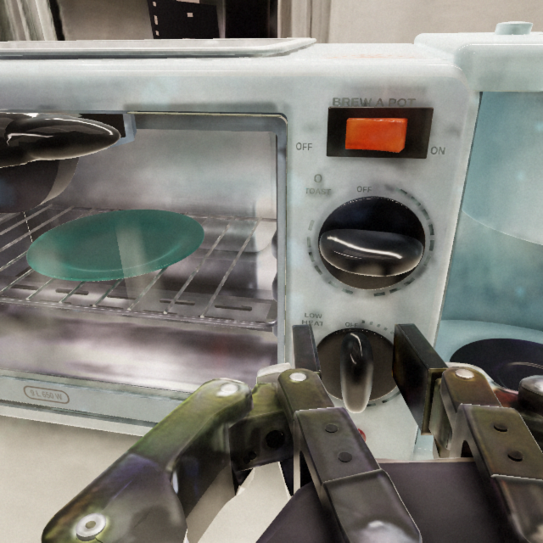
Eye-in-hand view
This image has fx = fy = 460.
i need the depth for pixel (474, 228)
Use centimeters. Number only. 27.8
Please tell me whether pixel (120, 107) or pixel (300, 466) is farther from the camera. pixel (120, 107)
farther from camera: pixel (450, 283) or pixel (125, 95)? pixel (450, 283)
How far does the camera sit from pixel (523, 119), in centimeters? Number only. 16.2
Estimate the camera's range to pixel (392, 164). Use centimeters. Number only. 15.0
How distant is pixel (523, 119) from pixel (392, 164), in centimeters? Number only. 5.4
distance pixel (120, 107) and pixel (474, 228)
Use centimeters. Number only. 21.3
